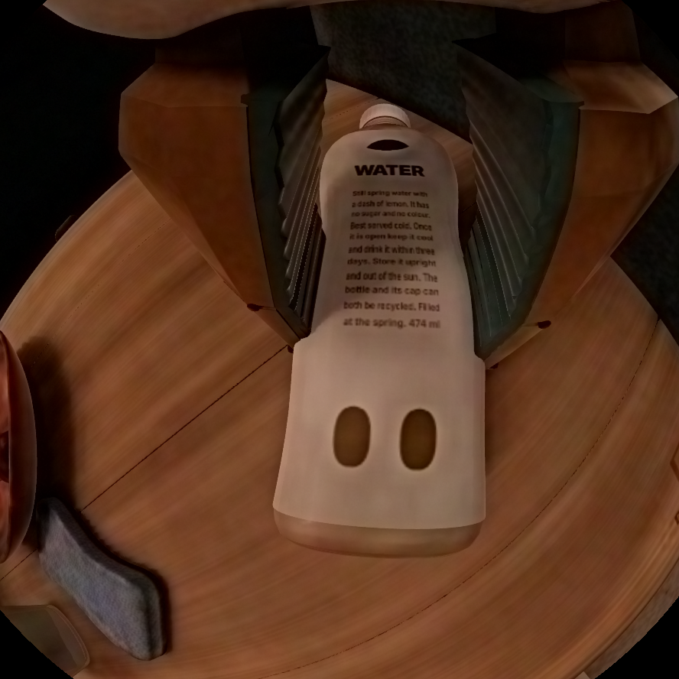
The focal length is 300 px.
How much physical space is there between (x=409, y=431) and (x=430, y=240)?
5.8 centimetres

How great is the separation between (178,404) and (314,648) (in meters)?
0.152

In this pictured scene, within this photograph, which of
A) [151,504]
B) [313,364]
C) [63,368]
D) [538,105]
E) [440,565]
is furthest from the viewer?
[63,368]

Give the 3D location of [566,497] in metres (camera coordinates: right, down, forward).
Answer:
(0.112, 0.079, 0.105)

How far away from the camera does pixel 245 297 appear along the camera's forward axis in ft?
0.212

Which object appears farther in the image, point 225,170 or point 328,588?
point 328,588

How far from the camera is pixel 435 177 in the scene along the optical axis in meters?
0.097

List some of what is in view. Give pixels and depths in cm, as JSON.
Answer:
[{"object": "blue grey sponge", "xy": [112, 580], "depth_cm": 9.6}, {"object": "red bowl", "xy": [3, 384], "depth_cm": 15.9}, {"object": "white water bottle", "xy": [386, 469], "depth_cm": 6.7}]

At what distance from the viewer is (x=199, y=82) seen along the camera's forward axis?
2.6cm

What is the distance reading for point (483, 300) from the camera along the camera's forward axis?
0.073 m

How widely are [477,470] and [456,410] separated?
1.7 centimetres

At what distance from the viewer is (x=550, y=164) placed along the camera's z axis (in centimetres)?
2.5

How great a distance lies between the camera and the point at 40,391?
164mm

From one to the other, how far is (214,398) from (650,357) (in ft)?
0.859

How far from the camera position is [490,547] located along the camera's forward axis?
4.11 inches

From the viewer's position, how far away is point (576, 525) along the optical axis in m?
0.098

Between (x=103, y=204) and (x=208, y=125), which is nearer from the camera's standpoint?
(x=208, y=125)

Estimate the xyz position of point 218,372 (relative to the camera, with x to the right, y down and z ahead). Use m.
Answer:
(-0.064, 0.018, 0.149)
